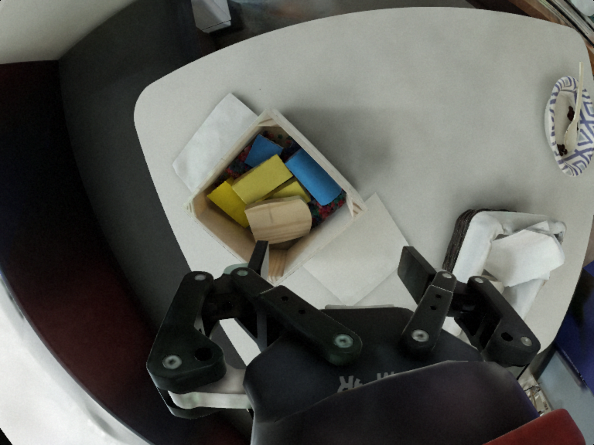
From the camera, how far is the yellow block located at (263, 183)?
26.2 centimetres
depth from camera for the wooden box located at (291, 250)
30.9 centimetres
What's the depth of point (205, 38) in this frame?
73.6 centimetres
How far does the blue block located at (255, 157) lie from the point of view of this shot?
26.1 centimetres
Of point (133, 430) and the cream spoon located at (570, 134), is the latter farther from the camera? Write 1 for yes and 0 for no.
0
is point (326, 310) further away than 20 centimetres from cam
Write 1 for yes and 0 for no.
0
